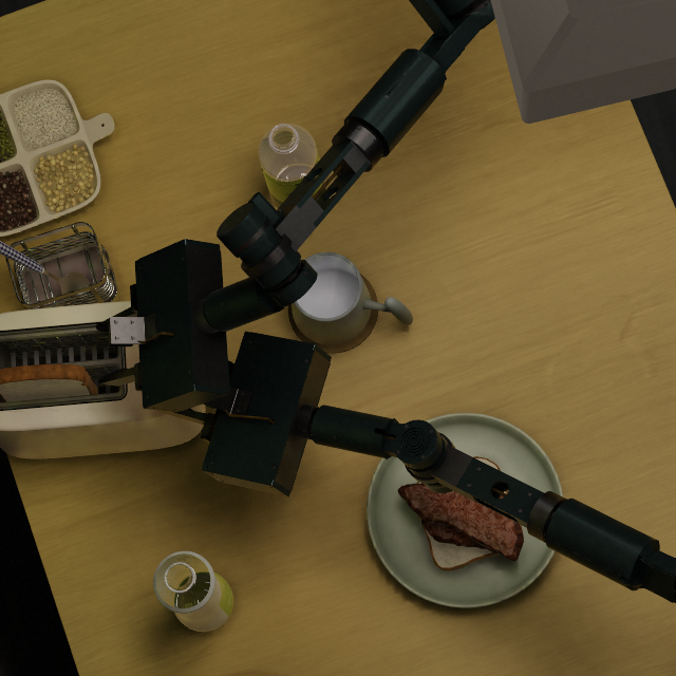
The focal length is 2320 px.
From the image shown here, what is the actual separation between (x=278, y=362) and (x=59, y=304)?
0.330 meters

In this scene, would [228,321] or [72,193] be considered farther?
[72,193]

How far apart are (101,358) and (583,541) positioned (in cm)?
62.9

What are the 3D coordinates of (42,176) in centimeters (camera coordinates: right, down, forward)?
(-33.5, -18.3, 263.2)

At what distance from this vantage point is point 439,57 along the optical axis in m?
2.202

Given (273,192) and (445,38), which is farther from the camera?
(273,192)

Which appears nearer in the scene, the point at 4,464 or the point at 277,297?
the point at 277,297

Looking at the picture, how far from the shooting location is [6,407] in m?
2.421

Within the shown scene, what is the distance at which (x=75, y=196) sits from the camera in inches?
103.42

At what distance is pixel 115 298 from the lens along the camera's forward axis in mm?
2589

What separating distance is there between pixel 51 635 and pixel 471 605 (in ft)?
3.246

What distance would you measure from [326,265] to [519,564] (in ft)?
1.287

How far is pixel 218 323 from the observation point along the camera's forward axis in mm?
2196

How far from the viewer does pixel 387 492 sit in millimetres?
2527

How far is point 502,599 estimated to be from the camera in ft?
8.095

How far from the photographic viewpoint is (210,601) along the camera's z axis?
2.383 metres

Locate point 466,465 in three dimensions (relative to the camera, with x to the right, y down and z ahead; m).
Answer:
(0.126, 0.125, 2.268)
